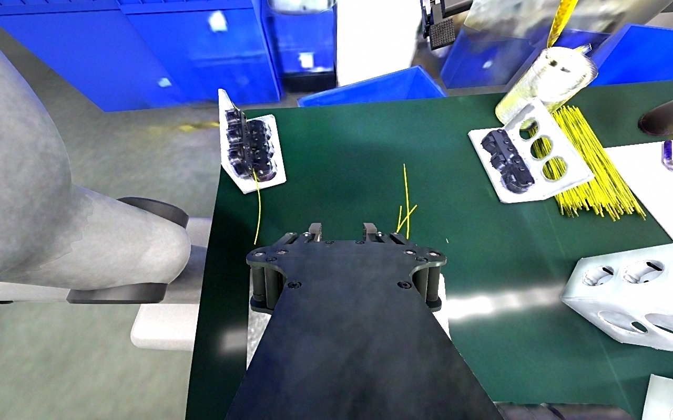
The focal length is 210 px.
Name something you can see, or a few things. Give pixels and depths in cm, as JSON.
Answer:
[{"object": "round holder", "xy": [566, 74], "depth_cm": 36.9}, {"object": "socket assembly", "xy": [511, 179], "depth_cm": 39.1}]

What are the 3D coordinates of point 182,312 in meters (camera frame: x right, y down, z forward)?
(-0.536, 0.357, 0.721)

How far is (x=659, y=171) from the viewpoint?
430 millimetres

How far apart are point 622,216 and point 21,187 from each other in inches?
31.60

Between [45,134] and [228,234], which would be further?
[228,234]

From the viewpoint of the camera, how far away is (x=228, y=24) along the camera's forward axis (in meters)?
1.09

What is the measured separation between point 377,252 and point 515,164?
459mm

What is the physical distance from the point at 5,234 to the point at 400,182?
456mm

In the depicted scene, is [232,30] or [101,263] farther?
[232,30]

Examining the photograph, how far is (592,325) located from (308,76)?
5.557 feet

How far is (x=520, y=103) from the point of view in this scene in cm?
43.2

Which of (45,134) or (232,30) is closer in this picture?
(45,134)

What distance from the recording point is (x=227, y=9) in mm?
1033

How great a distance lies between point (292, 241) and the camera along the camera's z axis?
0.445ft

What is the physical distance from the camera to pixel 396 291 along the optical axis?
0.216 ft

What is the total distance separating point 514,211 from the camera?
1.288 ft

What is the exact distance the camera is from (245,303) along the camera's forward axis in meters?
0.33

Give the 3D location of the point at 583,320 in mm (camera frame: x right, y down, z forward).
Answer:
(382, 171, 321)
